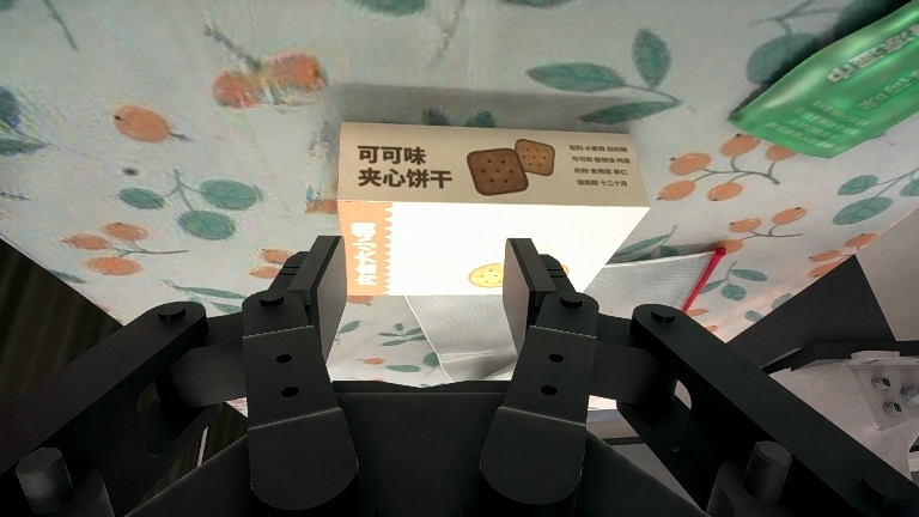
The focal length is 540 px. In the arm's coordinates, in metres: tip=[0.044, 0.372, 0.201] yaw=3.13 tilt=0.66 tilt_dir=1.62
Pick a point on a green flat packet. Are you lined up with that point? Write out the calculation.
Green flat packet: pixel (822, 98)
Going straight down, the gripper lands at: (414, 19)
Offset right in the picture ≈ 0.190 m
Offset up in the picture ≈ -0.037 m
Picture right, in the arm's axes = (cos(yaw), sin(yaw)) = (cos(3.13), sin(3.13)) = (-1.000, 0.012)
Picture up, in the arm's axes = (-sin(yaw), cos(yaw)) = (-0.012, -1.000)
Move = offset right × picture right + offset up × picture up = 0.190 × (-1.000, 0.012) + (-0.037) × (-0.012, -1.000) = (-0.190, 0.039) m
Goal = tip + move = (0.044, 0.372) + (-0.190, 0.039) = (-0.146, 0.411) m
Length of the move = √((-0.190)² + 0.039²) = 0.194 m
Lined up (within 0.02 m)? 0.194 ≥ 0.02, so no
